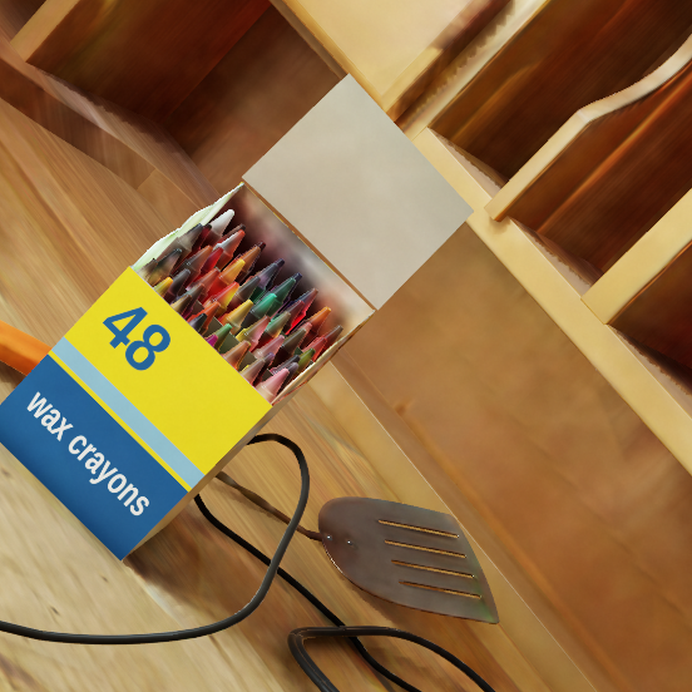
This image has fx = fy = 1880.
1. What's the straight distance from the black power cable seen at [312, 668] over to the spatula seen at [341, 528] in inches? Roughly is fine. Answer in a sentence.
The vector from the black power cable seen at [312, 668] to the spatula seen at [341, 528] has a length of 6 inches.
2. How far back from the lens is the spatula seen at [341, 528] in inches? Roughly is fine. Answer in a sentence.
The spatula seen at [341, 528] lies at roughly 34 inches from the camera.
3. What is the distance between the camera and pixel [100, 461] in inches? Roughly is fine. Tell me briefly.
Pixel [100, 461] appears at a camera distance of 27 inches.
